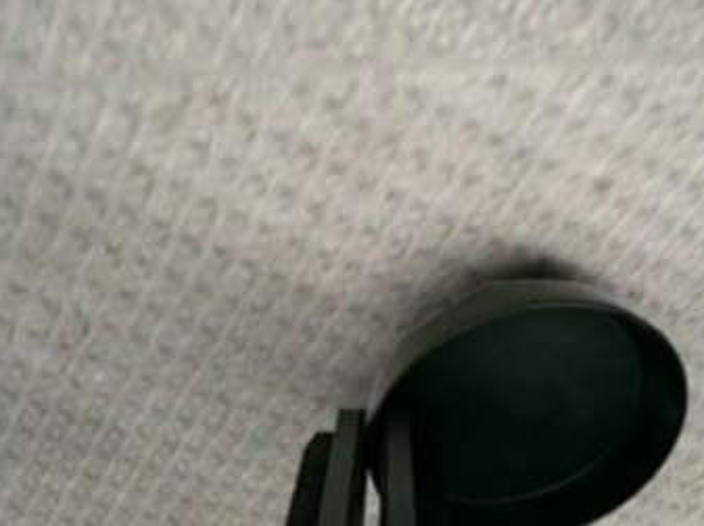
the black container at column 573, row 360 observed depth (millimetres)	110
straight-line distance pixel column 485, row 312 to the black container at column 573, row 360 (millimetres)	37
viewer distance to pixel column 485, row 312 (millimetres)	93
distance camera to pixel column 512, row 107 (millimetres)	103
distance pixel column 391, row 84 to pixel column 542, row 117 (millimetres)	38
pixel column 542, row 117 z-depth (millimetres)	104
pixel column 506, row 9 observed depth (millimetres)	95
